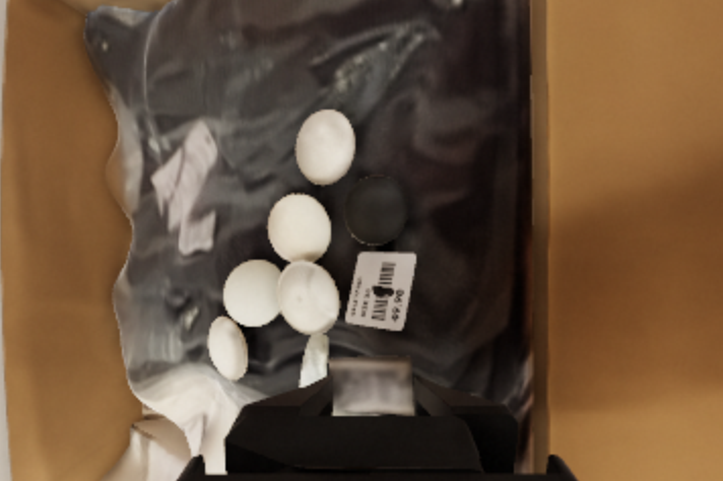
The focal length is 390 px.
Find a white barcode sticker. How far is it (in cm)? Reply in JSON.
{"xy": [390, 264], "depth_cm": 21.6}
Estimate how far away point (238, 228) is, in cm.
29.0
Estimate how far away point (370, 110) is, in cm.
25.3
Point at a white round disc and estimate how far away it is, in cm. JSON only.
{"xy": [244, 301], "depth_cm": 25.0}
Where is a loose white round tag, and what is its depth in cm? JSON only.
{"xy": [293, 220], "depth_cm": 23.8}
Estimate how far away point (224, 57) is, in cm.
27.4
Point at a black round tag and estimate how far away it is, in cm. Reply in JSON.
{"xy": [368, 199], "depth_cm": 21.8}
